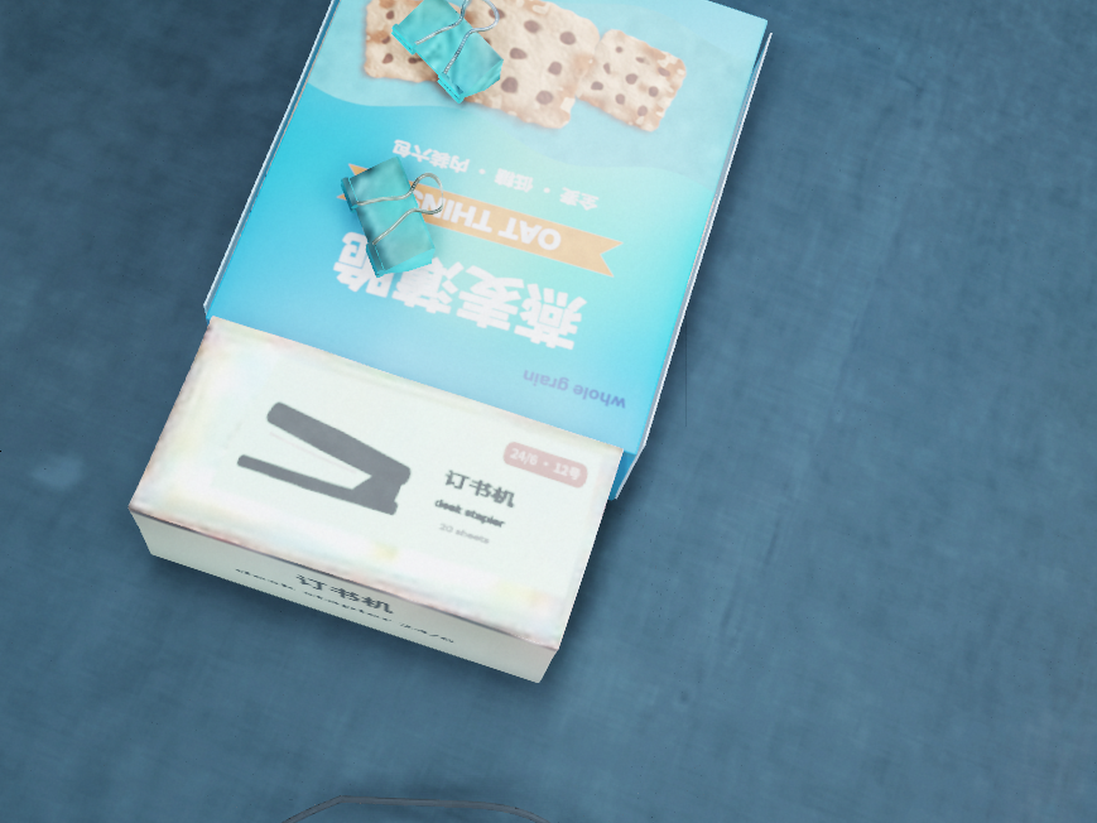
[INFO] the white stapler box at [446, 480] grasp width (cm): 7.8
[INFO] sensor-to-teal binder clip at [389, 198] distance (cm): 49.7
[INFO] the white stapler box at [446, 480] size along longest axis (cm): 12.6
